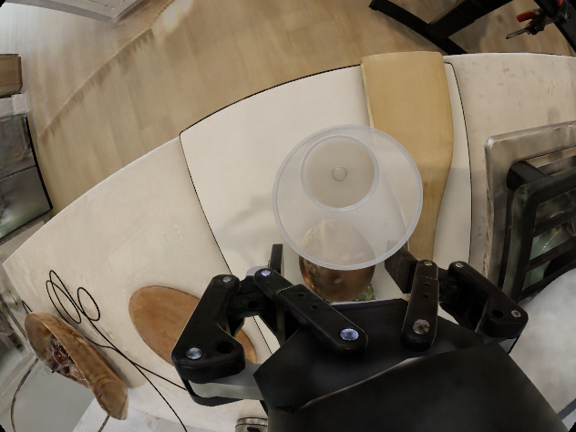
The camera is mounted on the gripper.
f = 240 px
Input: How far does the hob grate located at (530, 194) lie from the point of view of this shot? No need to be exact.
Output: About 0.11 metres.
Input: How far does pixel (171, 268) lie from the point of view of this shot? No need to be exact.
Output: About 0.23 metres.
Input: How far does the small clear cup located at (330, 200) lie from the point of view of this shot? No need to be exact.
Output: About 0.17 metres.
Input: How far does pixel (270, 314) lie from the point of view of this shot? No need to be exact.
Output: About 0.12 metres.
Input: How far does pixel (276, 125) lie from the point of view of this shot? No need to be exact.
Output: About 0.16 metres.
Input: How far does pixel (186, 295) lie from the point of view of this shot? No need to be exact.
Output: About 0.24 metres.
